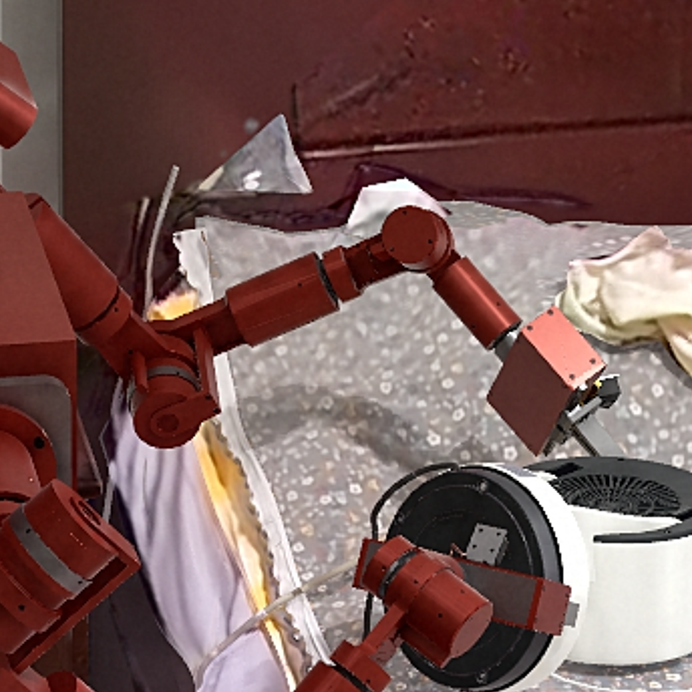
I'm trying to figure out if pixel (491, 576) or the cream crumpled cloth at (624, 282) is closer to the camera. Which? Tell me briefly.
Pixel (491, 576) is nearer.
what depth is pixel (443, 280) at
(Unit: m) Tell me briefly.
The camera is 4.53 metres from pixel (443, 280).
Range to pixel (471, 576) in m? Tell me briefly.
I'd estimate 4.05 metres.
